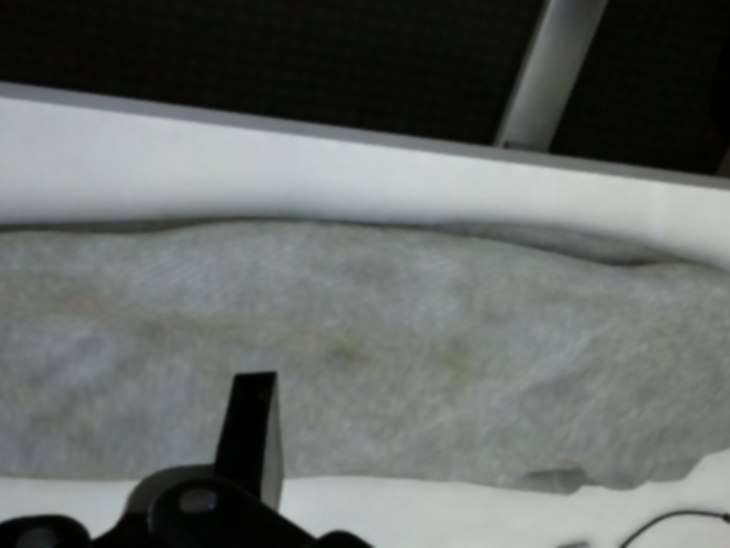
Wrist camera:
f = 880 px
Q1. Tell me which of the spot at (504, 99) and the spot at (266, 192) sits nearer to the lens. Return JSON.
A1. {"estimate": "spot at (266, 192)"}

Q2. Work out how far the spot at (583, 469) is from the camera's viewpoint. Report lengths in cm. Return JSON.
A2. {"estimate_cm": 71.2}

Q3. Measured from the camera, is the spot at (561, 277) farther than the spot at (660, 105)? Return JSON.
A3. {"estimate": false}

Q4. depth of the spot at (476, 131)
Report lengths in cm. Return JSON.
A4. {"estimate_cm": 145.4}

